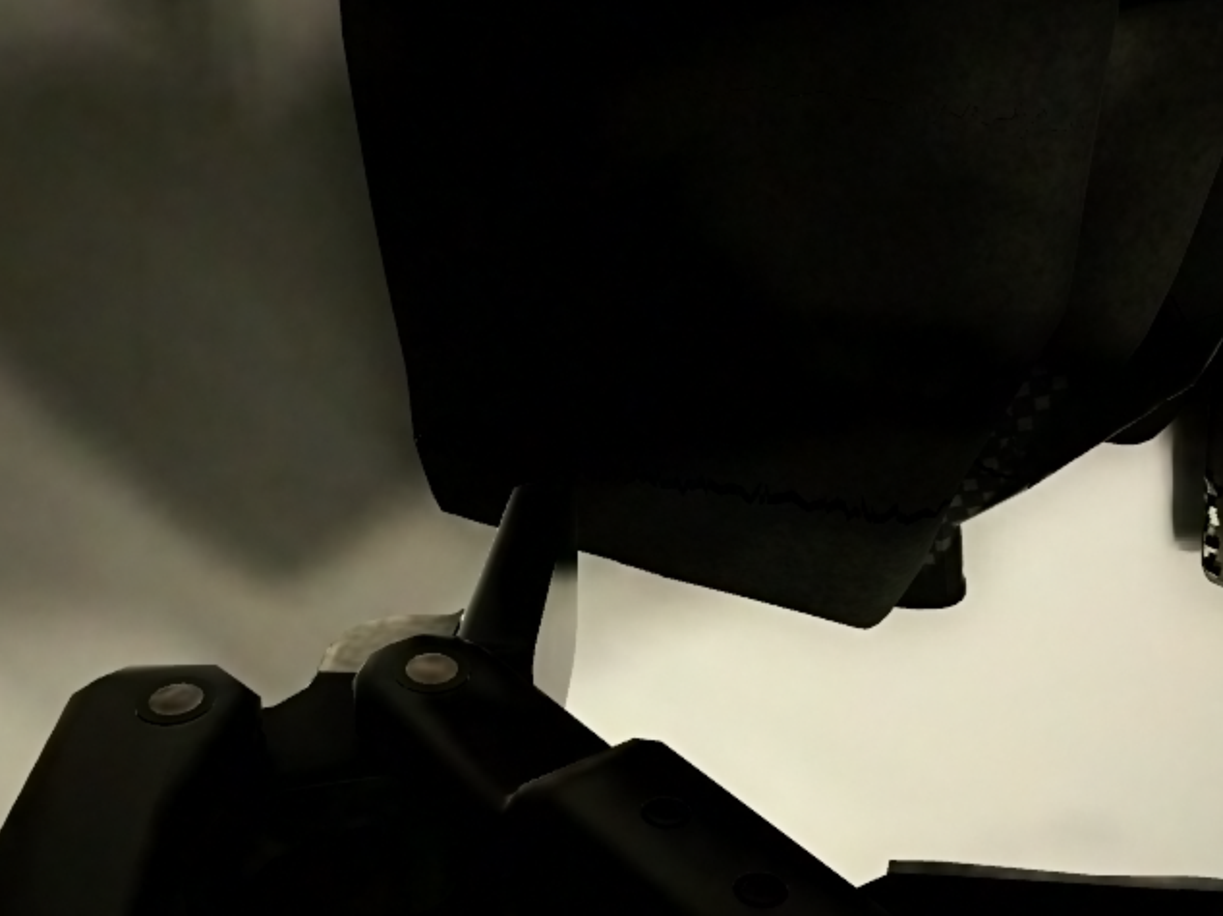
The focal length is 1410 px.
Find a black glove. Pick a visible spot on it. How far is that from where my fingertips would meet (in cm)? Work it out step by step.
Where the fingertips would meet: pixel (944, 534), depth ~ 17.0 cm
Black glove: pixel (511, 273), depth ~ 21.5 cm
Forward = object depth - fingertip depth = 21.5 - 17.0 = 4.5 cm
Right of the fingertips ~ -5.8 cm
Down from the fingertips ~ -4.0 cm
Distance = sqrt(forward**2 + right**2 + down**2) = sqrt(4.5**2 + (-5.8)**2 + (-4.0)**2) = 8.4 cm
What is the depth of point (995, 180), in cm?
18.8
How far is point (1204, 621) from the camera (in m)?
0.275
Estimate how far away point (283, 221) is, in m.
0.251
